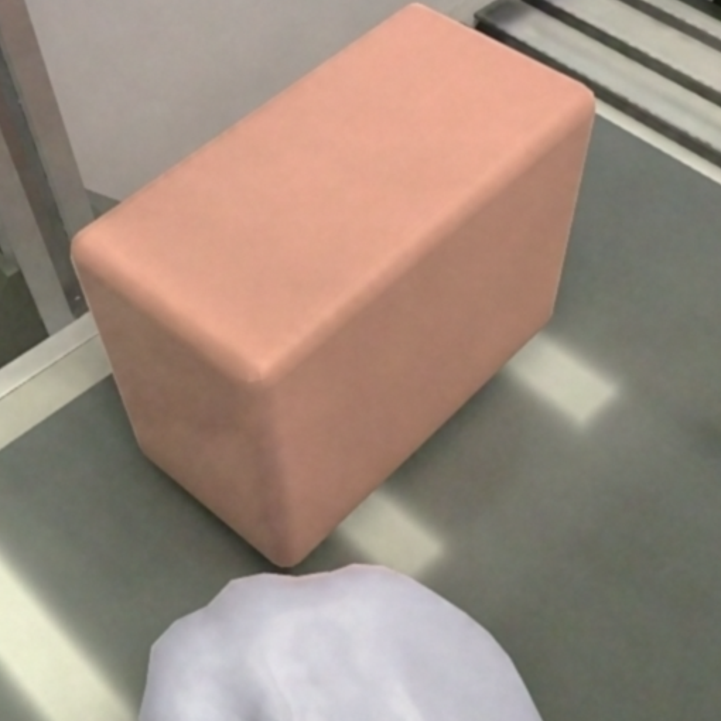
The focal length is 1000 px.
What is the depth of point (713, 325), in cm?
33.4
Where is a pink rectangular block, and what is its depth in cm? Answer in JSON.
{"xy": [443, 263], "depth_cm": 24.3}
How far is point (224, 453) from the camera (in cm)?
24.9
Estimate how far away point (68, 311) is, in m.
0.34
